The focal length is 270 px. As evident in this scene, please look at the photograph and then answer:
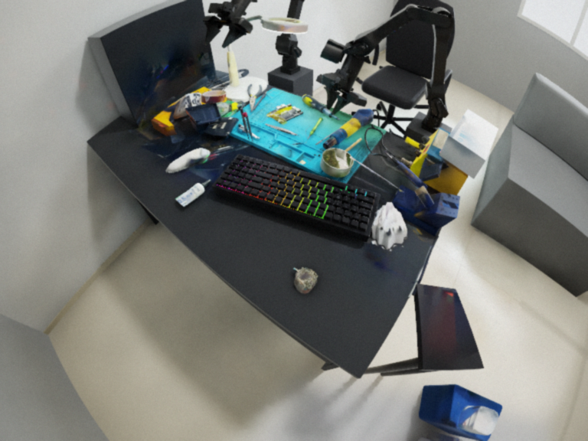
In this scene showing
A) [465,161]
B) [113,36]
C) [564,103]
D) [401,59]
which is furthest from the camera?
[401,59]

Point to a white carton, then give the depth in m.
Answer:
[470, 131], 0.528 m

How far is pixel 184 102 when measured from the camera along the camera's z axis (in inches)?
31.37

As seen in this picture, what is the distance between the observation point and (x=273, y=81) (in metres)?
1.036

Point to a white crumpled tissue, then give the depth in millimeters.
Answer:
(384, 232), 556 millimeters

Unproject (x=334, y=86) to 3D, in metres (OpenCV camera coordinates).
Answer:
(0.118, -0.393, 0.714)

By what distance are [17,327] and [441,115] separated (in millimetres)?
2043

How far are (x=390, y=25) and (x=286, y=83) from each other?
0.529 metres

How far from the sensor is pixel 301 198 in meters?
0.585

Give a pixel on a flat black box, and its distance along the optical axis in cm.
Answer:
[213,133], 74.9 cm

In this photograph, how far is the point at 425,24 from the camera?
4.046ft

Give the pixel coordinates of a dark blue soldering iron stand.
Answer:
(418, 214)

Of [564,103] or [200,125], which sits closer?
[200,125]

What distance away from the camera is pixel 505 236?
3.948ft

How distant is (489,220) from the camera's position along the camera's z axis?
122.4cm

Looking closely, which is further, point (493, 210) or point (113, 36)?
point (493, 210)

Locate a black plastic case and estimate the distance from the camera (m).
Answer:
(204, 114), 0.779 m

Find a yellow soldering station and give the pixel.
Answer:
(429, 172)

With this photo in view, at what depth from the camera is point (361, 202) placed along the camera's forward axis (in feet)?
1.892

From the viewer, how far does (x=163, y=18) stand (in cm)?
65.1

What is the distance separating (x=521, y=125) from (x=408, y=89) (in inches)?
31.62

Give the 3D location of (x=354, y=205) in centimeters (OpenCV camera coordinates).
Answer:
(13.2, -3.3, 57.8)

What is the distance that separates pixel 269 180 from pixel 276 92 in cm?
48.3
